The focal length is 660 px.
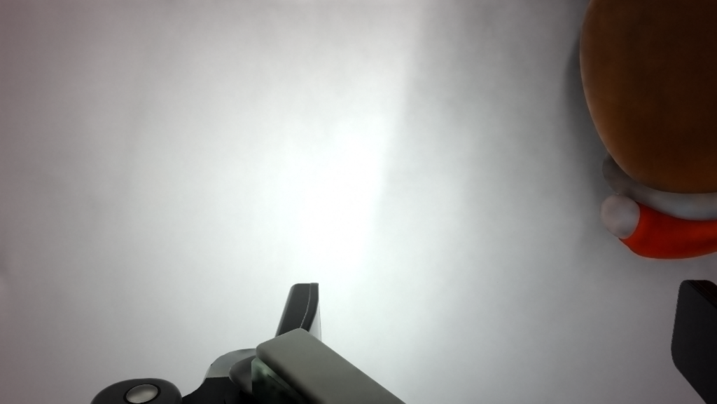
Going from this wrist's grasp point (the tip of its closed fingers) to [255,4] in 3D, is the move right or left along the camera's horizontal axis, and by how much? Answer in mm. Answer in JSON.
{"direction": "left", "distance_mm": 78}

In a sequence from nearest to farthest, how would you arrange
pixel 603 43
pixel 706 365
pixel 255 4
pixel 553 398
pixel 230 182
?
1. pixel 706 365
2. pixel 603 43
3. pixel 255 4
4. pixel 230 182
5. pixel 553 398

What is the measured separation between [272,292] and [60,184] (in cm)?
11.3

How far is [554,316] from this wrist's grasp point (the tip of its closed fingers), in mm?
171

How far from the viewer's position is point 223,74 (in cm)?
29.6

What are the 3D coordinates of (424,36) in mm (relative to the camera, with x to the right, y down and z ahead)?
(29, -72, 287)

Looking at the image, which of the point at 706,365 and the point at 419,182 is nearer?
the point at 706,365

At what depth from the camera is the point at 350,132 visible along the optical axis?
30.1 centimetres

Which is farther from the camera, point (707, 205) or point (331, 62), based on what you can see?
point (331, 62)

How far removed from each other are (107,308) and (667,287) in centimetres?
27.4

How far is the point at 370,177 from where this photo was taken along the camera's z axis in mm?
306

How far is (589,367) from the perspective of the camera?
1.081 feet

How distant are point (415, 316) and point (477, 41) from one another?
13.3 centimetres

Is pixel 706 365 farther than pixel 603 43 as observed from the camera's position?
No

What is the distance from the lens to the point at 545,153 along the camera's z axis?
0.300 metres

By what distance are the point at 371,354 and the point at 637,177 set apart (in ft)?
0.508

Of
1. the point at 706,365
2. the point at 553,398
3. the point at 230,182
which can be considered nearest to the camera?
the point at 706,365

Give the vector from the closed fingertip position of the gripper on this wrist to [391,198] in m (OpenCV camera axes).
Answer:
(-0.018, -0.025, 0.142)

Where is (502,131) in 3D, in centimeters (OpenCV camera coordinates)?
(6.5, -3.2, 29.8)

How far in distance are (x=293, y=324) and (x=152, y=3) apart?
208 mm

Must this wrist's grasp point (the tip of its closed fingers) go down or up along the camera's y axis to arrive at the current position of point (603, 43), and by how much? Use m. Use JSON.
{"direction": "up", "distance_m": 0.077}

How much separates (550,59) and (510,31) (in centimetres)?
2.1

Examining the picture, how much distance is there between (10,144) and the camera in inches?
12.18

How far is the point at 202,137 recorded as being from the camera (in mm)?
305

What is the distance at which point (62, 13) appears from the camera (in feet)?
0.955

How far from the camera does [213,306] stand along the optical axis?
32.9 cm

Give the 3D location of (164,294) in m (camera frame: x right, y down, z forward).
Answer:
(-0.096, 0.046, 0.328)
